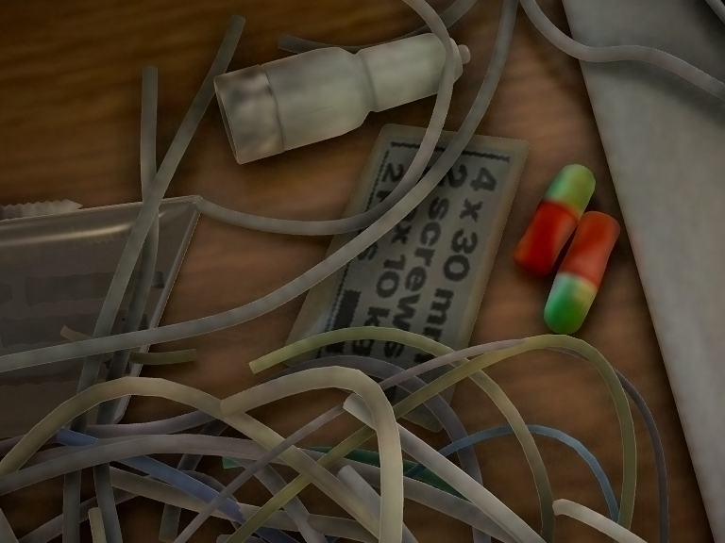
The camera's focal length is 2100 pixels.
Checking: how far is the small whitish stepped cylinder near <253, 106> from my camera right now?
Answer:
roughly 50.4 centimetres
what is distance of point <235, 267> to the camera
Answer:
roughly 51.4 centimetres
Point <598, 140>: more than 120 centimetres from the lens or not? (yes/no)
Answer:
no
